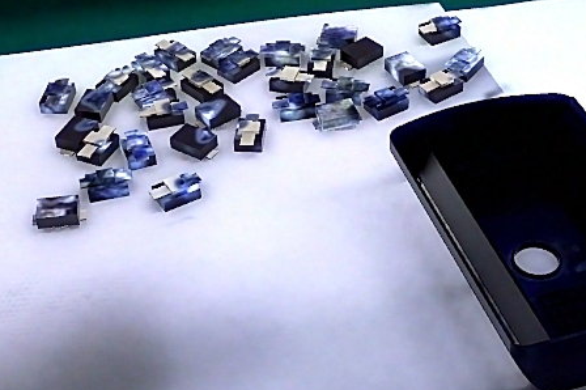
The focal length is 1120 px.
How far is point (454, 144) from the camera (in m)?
0.739
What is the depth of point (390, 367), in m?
0.617
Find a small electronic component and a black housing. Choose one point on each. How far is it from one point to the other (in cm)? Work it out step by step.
Small electronic component: at (170, 193), depth ≈ 71.8 cm
Black housing: at (551, 155), depth ≈ 73.4 cm
Offset across the image ≈ 24.8 cm
Depth offset = 73.4 − 71.8 = 1.6 cm
Distance = √(offset across the image² + depth offset²) = √(24.8² + 1.6²) = 24.9 cm
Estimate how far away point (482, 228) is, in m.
0.646
